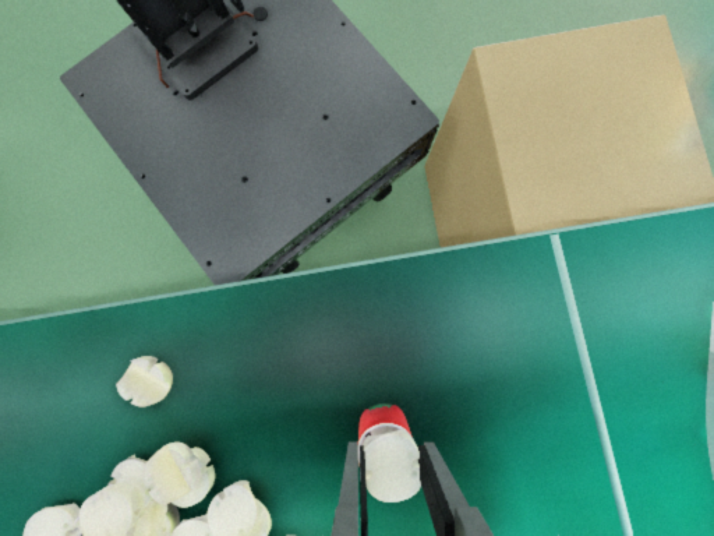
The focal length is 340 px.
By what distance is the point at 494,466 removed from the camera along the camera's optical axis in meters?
0.189

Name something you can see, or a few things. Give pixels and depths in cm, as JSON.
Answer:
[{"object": "white insert", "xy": [396, 448], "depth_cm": 14.0}]

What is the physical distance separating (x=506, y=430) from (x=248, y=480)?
149 millimetres

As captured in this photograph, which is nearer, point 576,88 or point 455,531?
point 455,531

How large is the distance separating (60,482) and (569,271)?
32.0 cm

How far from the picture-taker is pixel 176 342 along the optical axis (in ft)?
0.662

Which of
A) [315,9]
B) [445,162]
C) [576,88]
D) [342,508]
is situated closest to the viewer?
[342,508]

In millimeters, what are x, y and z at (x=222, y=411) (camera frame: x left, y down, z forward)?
(78, 83, 197)

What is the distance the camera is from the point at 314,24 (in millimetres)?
645

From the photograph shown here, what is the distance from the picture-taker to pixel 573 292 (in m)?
0.198

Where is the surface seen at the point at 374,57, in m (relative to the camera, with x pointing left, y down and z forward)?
(-0.033, -0.393, 0.633)

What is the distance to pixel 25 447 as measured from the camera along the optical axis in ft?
0.648

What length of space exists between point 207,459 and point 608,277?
0.254 m

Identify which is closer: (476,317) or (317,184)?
(476,317)

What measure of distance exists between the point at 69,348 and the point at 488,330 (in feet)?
0.821

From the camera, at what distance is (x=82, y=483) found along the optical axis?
194mm

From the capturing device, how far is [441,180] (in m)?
0.840

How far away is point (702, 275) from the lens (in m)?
0.197
